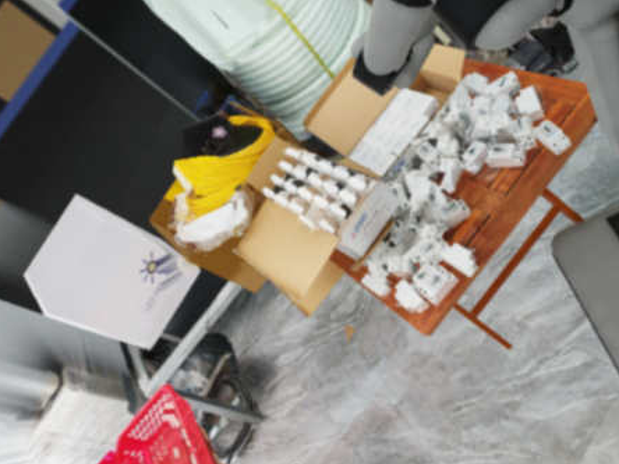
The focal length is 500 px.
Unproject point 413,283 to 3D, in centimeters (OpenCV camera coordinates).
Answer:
(22.1, 11.1, 107.7)

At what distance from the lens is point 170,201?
1.43 meters

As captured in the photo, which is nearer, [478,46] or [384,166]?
[478,46]

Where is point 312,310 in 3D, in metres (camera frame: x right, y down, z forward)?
(0.007, 0.179, 1.138)

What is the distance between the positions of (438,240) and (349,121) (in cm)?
41.7

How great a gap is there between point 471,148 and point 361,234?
32.3cm

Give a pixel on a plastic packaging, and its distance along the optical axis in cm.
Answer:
(236, 219), 116.2 cm

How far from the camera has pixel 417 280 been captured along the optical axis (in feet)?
3.47

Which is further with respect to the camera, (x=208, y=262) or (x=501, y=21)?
(x=208, y=262)

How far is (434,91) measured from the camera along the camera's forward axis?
52.07 inches

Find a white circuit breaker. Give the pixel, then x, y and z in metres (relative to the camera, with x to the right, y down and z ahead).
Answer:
(545, 135), at (0.474, -0.193, 1.034)

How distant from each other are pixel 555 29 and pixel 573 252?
1.777 feet

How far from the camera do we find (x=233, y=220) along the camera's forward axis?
45.92 inches

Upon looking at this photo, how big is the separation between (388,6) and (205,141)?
2.395ft

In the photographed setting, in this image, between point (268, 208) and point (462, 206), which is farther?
point (268, 208)

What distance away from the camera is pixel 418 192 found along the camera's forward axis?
112.6cm

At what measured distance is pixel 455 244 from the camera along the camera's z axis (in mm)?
1052

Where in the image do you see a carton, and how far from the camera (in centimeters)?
(272, 243), 115.6 centimeters

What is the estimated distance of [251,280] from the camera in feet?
4.46

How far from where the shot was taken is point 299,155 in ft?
3.83
